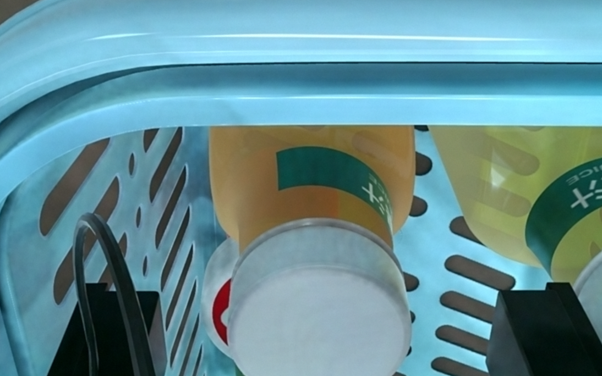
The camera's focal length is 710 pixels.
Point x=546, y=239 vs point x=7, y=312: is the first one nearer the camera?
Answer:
No
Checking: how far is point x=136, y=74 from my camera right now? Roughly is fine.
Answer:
About 11 cm from the camera.
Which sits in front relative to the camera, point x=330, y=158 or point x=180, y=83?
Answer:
Pretty sure it's point x=180, y=83.
